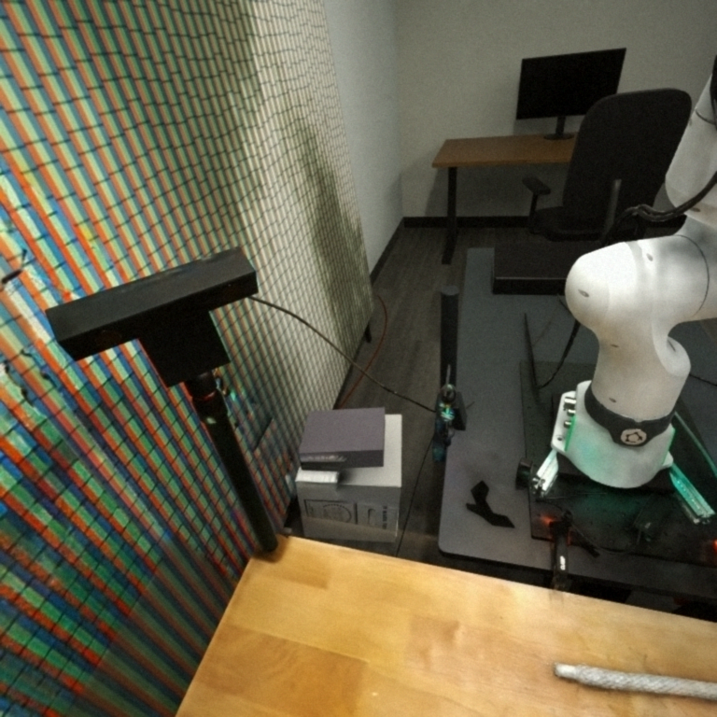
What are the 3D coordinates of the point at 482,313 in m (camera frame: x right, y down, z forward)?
(0.356, -0.130, 1.213)

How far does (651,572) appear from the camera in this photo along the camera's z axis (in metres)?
0.61

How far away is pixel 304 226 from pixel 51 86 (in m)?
0.94

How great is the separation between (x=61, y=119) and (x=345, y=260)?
1.39 metres

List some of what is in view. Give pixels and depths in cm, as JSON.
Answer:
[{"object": "rope", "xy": [636, 681], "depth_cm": 50.6}]

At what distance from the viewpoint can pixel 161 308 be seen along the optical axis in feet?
1.32

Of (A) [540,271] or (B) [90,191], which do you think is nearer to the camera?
(B) [90,191]

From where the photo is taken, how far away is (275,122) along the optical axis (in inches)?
52.09

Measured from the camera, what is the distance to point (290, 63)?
1419 millimetres

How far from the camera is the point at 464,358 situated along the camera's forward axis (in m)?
1.06

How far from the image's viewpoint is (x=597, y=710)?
501mm

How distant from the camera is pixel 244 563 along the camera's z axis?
3.837 feet

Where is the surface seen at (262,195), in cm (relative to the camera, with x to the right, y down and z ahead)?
(-28.4, -48.3, 125.0)

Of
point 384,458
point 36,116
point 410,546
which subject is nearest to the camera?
point 36,116

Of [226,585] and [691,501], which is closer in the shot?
[691,501]

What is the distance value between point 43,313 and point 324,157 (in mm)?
1357

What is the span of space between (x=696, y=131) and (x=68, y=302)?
61.4 centimetres

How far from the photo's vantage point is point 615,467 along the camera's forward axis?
0.67m
